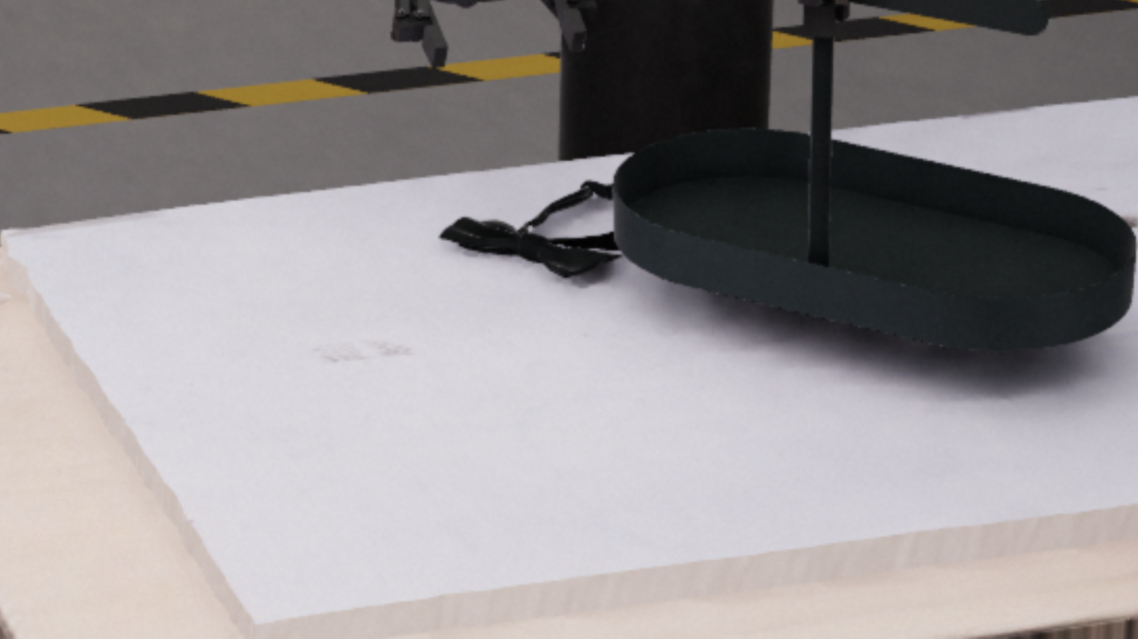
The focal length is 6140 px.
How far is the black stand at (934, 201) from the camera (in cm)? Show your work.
True size ~ 27.6 cm
Endpoints: (667, 139), (1135, 249)
Apparent size = sqrt((1135 - 667)**2 + (249 - 139)**2) = 481 px
Distance = focal length * true size / apparent size = 6140 * 27.6 / 481 = 352.3 cm
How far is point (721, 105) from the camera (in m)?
3.737
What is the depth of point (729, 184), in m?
3.447
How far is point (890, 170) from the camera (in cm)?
342.1
